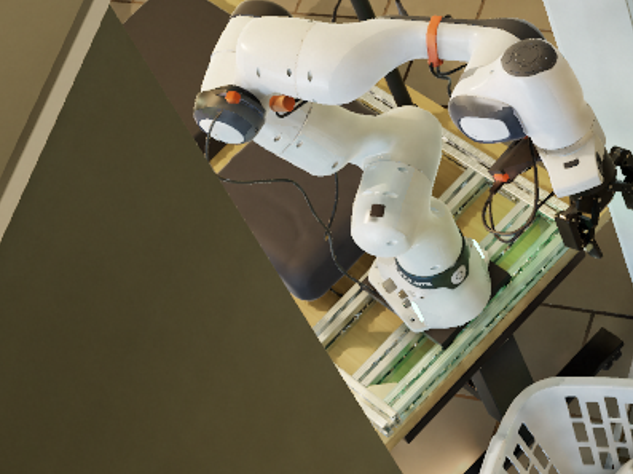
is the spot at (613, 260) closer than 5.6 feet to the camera No.
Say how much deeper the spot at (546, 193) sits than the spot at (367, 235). Around 1.3 feet.
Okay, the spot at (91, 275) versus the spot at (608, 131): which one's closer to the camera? The spot at (91, 275).
